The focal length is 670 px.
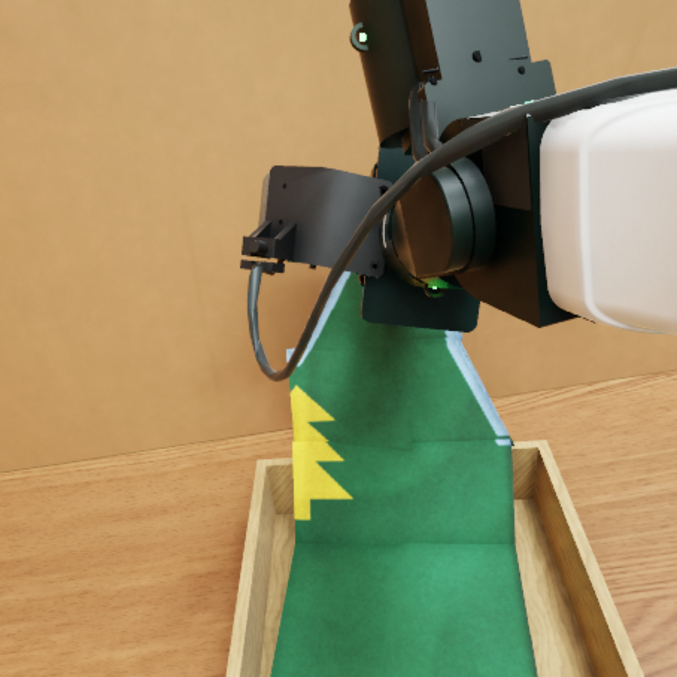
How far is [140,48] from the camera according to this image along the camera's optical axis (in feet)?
1.513

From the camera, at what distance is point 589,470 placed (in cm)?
56.1

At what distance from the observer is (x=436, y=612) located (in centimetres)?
44.2

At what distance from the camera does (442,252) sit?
205 mm

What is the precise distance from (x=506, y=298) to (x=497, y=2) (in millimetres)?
116

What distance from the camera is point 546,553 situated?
0.486 m

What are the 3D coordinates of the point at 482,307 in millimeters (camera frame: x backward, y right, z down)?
(-603, 128, -27)

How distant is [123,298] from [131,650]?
0.889 feet

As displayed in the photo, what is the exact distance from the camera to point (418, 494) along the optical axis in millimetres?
494

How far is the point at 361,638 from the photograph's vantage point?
1.409 ft

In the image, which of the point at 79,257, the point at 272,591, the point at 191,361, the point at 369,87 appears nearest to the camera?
the point at 369,87

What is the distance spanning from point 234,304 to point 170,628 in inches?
10.16

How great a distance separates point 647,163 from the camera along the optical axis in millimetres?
146

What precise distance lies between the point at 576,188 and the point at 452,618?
13.83 inches

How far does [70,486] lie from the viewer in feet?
1.967

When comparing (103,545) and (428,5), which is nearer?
(428,5)

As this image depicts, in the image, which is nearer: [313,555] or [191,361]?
[313,555]

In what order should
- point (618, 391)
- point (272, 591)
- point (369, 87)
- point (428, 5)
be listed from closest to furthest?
point (428, 5) → point (369, 87) → point (272, 591) → point (618, 391)

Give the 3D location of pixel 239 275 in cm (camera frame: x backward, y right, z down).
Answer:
(-55.6, -8.3, -5.3)

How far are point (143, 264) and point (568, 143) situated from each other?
0.433 metres

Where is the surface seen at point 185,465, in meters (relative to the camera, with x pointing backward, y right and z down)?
(-0.610, -0.141, 0.118)

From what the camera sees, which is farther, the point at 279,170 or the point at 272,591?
the point at 272,591

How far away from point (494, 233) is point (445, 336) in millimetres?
288
